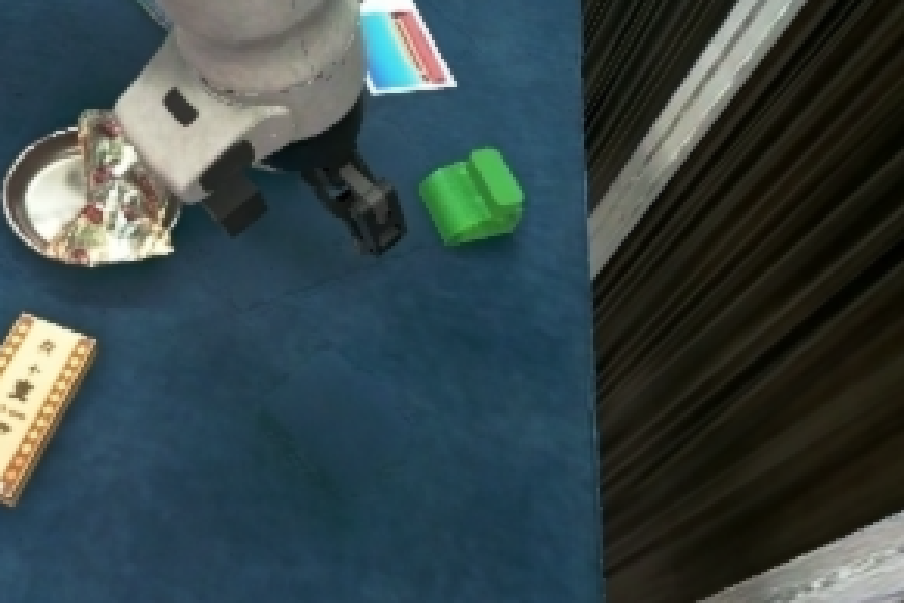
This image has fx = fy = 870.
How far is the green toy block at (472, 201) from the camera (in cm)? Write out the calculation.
True size ≈ 7.5 cm
Edge pixels: (434, 220), (515, 180)
Apparent size = √((515 − 434)² + (220 − 180)²) = 90 px
Distance from the camera = focal length × true size ÷ apparent size = 870 × 7.5 ÷ 90 = 72.5 cm
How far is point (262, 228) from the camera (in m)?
0.712
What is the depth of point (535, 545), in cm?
60.6
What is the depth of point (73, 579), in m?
0.541
